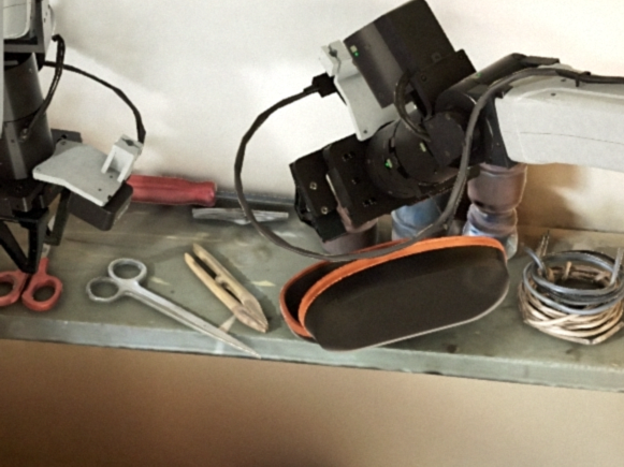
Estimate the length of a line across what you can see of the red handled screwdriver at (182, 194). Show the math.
Actual span ≈ 2.4 cm
Endpoints: (182, 205), (184, 179)
Span in pixels = √((184 − 182)² + (205 − 179)²) = 26 px
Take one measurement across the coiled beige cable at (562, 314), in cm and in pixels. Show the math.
Actual span ≈ 9.0 cm
Endpoints: (519, 307), (623, 324)
Span in pixels = √((623 − 519)² + (324 − 307)²) = 105 px
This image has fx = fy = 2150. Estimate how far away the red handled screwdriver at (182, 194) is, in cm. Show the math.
Distance = focal length × actual span ÷ span in pixels = 2150 × 2.4 ÷ 26 = 198.5 cm
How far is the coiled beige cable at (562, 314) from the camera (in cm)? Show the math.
Distance = focal length × actual span ÷ span in pixels = 2150 × 9.0 ÷ 105 = 184.3 cm
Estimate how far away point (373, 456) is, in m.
2.143
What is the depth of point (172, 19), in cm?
187.0
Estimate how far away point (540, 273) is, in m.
1.872
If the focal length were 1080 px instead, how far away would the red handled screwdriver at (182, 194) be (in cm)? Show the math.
Distance = focal length × actual span ÷ span in pixels = 1080 × 2.4 ÷ 26 = 99.7 cm
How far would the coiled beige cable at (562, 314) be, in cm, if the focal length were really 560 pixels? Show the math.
Distance = focal length × actual span ÷ span in pixels = 560 × 9.0 ÷ 105 = 48.0 cm
